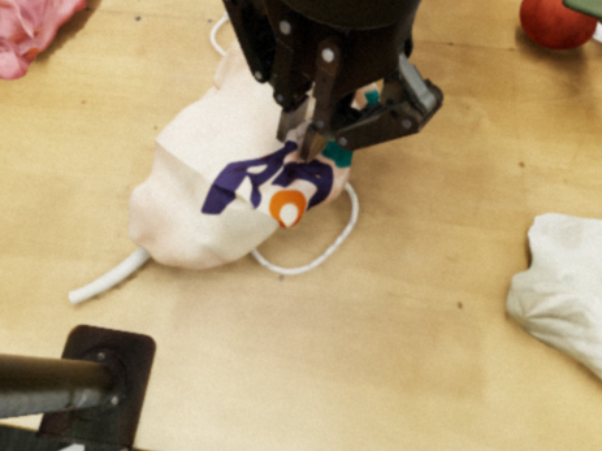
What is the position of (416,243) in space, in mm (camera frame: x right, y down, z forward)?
(106, 14, 415)

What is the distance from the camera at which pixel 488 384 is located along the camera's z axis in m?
0.38

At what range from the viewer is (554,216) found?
39.6cm

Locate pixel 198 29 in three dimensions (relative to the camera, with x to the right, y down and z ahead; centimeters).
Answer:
(-12.7, -24.1, 49.7)

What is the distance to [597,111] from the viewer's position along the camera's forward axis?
47.1 cm

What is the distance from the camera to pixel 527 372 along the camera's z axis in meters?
0.38

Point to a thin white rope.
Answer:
[261, 259]

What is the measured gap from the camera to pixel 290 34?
20.0cm

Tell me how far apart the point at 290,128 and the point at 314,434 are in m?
0.24

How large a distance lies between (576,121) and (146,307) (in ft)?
1.55

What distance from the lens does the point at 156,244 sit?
0.35m

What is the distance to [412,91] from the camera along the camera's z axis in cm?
19.6

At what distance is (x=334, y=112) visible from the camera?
0.24m

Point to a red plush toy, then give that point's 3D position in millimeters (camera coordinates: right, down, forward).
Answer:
(566, 16), at (270, -217, 441)

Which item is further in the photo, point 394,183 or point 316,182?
point 394,183

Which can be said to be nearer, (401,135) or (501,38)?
(401,135)

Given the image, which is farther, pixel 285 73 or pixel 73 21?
pixel 73 21

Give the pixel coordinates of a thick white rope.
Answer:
[81, 293]

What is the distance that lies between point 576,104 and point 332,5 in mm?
427

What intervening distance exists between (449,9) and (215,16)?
0.29 meters
